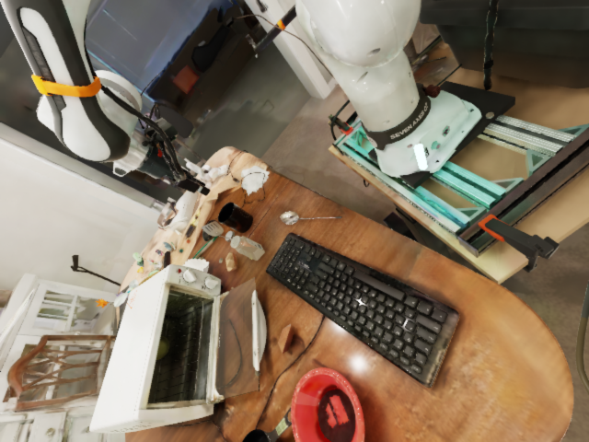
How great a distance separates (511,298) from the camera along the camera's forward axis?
37.7 cm

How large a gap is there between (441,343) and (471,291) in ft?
0.345

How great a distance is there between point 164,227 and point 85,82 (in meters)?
0.909

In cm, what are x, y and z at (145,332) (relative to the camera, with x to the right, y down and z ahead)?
(-37.2, 28.0, 59.6)

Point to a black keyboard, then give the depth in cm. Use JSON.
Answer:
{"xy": [352, 292], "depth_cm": 51.5}

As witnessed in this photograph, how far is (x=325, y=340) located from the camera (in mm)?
526

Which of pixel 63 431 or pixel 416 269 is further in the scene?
pixel 63 431

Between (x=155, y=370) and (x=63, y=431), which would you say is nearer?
(x=155, y=370)

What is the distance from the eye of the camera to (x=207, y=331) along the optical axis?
0.728m

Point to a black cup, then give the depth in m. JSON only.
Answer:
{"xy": [233, 214], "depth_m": 0.809}

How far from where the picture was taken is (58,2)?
27.5cm

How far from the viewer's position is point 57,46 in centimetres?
29.7

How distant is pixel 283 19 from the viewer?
0.857 metres

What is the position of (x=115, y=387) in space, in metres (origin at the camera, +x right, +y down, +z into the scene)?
(-0.430, 0.399, 0.571)

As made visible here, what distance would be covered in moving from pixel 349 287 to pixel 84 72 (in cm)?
57.4

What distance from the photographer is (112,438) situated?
1.533 meters

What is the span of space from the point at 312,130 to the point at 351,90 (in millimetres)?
1963

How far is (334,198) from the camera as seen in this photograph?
173.3cm

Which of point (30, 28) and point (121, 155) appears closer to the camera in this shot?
point (30, 28)

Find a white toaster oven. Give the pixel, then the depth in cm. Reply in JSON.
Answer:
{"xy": [210, 335], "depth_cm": 69.5}
